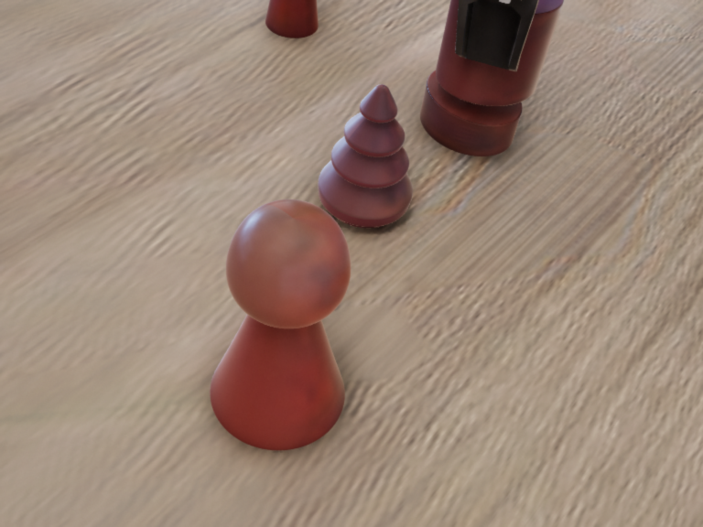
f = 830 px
Let me know whether the maroon tree-shaped cone at (376, 165) exceeds 1 cm in width.
(1) Yes (2) No
=> 1
Which is the closer of the two, the red pawn or the maroon tree-shaped cone at (376, 165)?
(1) the maroon tree-shaped cone (2) the red pawn
=> 2
